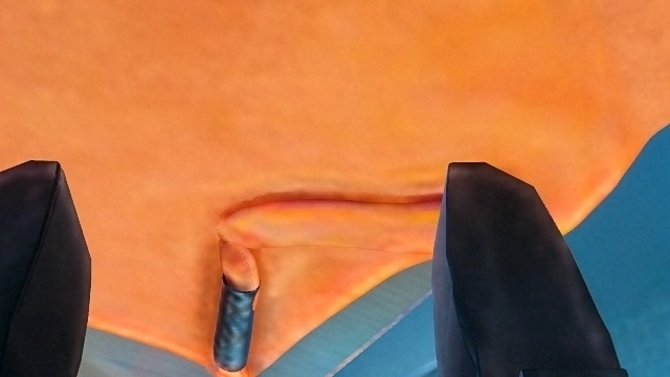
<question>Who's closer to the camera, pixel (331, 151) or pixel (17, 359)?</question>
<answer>Pixel (17, 359) is the nearer one.</answer>
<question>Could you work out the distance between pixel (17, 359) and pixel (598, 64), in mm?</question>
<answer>Approximately 158 millimeters.</answer>
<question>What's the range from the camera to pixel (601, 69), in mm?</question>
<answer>The depth is 199 millimeters.</answer>
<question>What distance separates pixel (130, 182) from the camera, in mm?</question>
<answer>Somewhere near 239 millimeters.</answer>
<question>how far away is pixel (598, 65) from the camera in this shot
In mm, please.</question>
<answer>It's about 198 millimeters away.</answer>
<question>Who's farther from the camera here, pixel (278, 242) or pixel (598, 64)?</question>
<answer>Pixel (278, 242) is farther.</answer>
